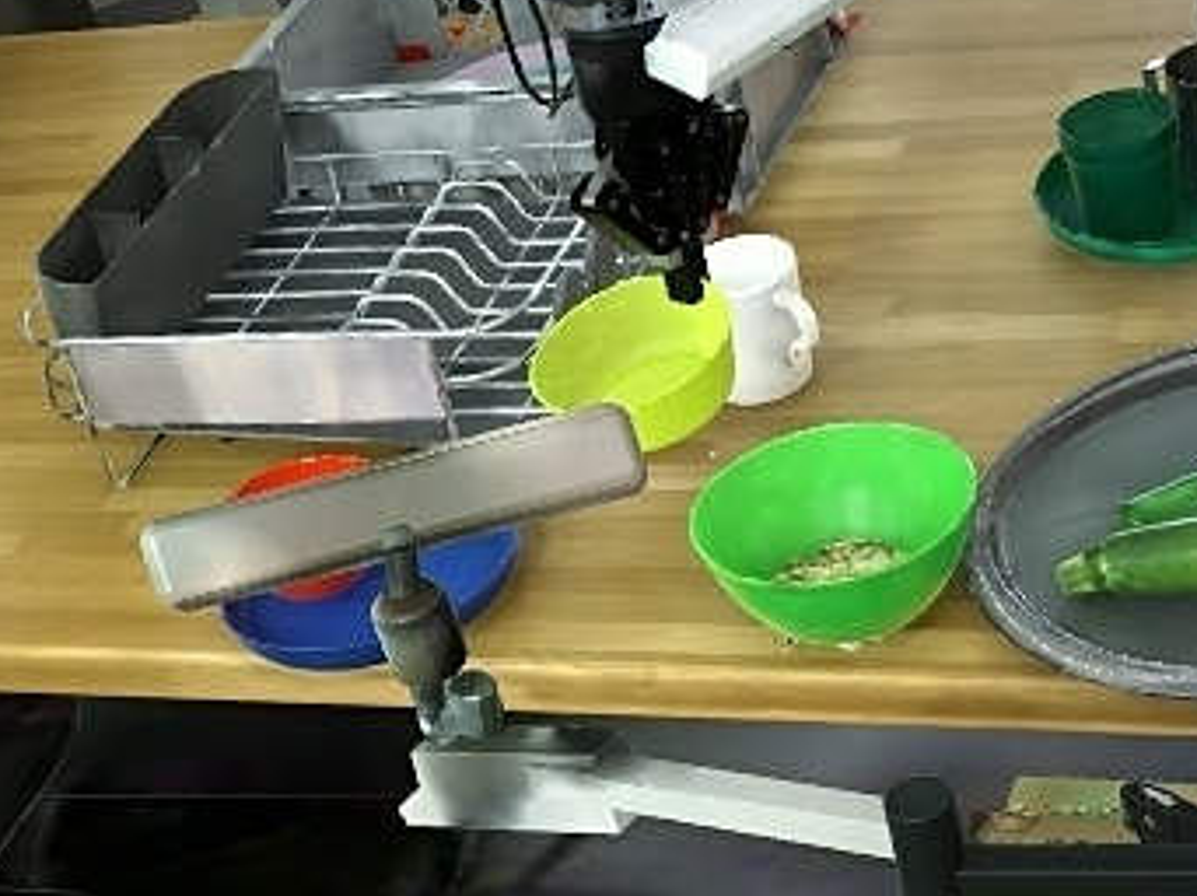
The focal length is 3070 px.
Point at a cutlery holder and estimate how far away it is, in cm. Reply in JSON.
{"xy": [211, 204], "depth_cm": 207.2}
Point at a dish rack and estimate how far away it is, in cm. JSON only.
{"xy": [488, 141], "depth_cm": 212.2}
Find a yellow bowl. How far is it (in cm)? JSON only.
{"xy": [600, 344], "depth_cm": 176.4}
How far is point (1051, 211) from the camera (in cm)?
200.4
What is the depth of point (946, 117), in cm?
217.2
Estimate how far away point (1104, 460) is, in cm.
175.4
